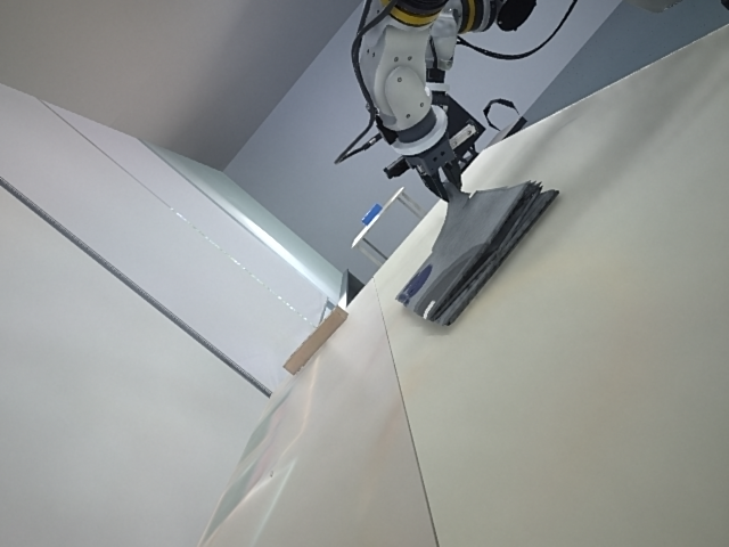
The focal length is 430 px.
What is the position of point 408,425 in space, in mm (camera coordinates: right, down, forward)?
(32, 109, 309)

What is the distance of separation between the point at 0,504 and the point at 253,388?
868 mm

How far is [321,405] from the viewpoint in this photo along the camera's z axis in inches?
22.18

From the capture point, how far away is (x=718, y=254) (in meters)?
0.181

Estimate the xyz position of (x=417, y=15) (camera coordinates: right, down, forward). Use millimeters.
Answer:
(43, -210, 351)

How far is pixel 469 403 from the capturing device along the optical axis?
0.858 ft

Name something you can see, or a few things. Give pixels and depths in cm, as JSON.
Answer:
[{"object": "wooden block", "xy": [320, 333], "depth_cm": 93.5}]

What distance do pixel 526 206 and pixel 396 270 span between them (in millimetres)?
447

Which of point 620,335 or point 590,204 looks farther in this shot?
point 590,204

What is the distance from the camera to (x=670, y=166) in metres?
0.263

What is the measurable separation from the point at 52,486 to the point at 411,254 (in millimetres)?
720

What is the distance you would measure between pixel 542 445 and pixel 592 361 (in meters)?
0.045

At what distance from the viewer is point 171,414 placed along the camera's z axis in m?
1.063

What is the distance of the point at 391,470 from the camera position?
283mm

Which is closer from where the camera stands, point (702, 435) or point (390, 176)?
point (702, 435)

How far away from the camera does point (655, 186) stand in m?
0.261

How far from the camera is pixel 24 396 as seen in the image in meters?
0.807

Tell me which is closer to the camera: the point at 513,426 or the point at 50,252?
the point at 513,426
